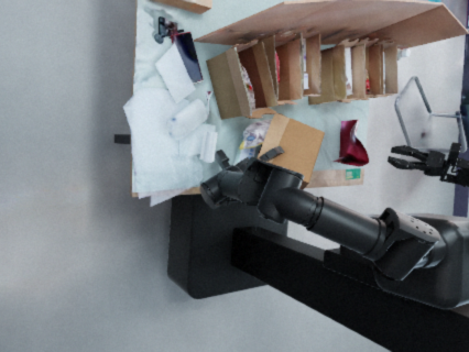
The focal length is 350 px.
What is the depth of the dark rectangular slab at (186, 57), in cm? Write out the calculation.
Actual size ≈ 16.4 cm
Edges: (180, 33), (193, 84)
Apparent size = √((193 - 180)² + (84 - 33)²) = 53 px
Distance from the camera = focal length × actual size / apparent size = 350 × 16.4 / 53 = 108.3 cm
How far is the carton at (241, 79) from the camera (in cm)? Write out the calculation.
Actual size ≈ 22.9 cm
Edges: (233, 46), (252, 118)
Apparent size = √((252 - 233)² + (118 - 46)²) = 74 px
Distance from the camera = focal length × actual size / apparent size = 350 × 22.9 / 74 = 108.3 cm
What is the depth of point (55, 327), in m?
1.51
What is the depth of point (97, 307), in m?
1.60
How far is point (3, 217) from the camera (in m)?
1.36
